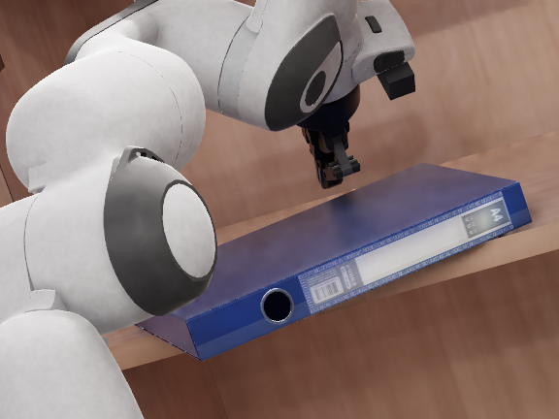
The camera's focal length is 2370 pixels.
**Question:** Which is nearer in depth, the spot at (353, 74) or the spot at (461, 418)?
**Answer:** The spot at (353, 74).

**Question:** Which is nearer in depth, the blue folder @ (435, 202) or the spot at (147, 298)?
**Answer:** The spot at (147, 298).

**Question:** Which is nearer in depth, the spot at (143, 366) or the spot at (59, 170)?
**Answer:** The spot at (59, 170).

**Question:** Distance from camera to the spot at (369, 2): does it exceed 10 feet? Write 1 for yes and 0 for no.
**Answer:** 0

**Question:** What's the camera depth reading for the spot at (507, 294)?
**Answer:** Approx. 8.1 feet.

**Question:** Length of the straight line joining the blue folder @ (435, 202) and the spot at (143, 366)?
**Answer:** Approx. 1.3 feet.

